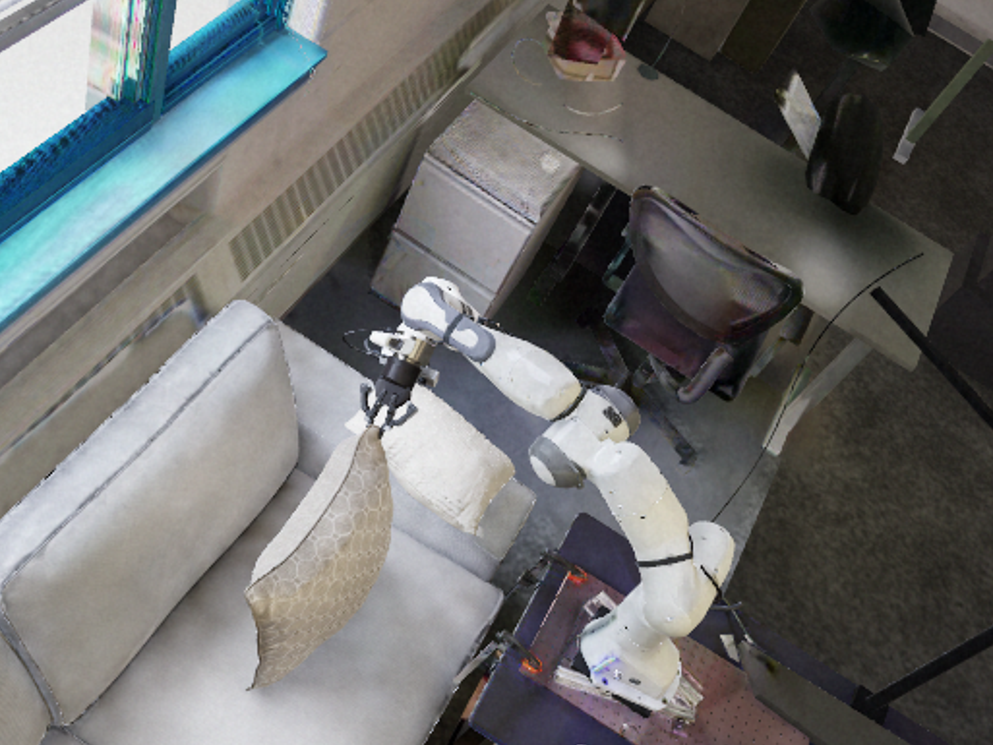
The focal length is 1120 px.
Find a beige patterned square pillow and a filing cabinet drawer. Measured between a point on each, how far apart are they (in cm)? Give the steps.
Beige patterned square pillow: at (304, 587), depth: about 212.6 cm
Filing cabinet drawer: at (451, 208), depth: about 329.5 cm
Difference in the image plane: about 102.6 cm
Depth difference = 329.5 - 212.6 = 116.9 cm
Total distance = sqrt(difference in the image plane^2 + depth difference^2) = sqrt(102.6^2 + 116.9^2) = 155.5 cm
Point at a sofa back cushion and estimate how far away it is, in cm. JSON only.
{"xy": [99, 531], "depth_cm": 215.3}
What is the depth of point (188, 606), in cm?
253.7
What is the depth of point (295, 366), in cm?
285.0
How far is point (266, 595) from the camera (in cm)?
206.3
